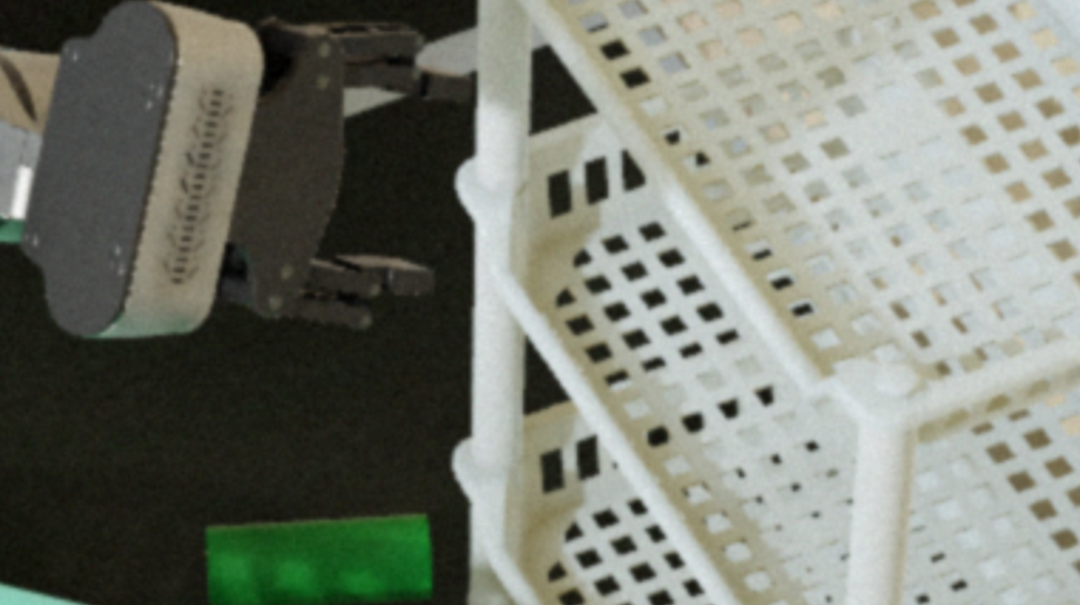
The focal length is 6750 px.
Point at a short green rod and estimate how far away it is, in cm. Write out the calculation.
Location: (302, 563)
Endpoints: (207, 570), (431, 556)
Span in the image = √((431 - 207)² + (570 - 556)²) = 224 px
Actual span ≈ 8.0 cm
Distance from the camera = focal length × actual span / span in the image = 6750 × 8.0 / 224 = 241.1 cm
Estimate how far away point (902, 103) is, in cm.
213.9
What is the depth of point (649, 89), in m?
2.145
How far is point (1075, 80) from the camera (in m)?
2.145
